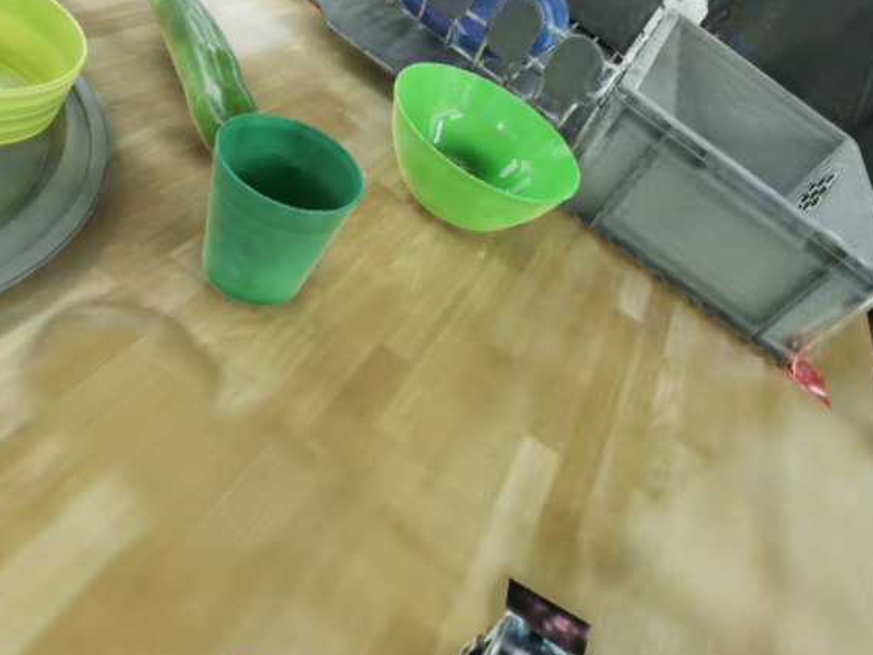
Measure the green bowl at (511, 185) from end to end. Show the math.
Actual span ≈ 13.4 cm
Edge pixels: (393, 101), (553, 207)
Span in the image = √((553 − 393)² + (207 − 101)²) = 192 px
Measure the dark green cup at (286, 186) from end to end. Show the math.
Actual span ≈ 10.1 cm
Edge pixels: (274, 304), (294, 120)
Span in the image = √((294 − 274)² + (304 − 120)²) = 185 px
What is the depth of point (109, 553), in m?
0.26
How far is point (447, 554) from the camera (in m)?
0.33
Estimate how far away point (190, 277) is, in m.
0.36
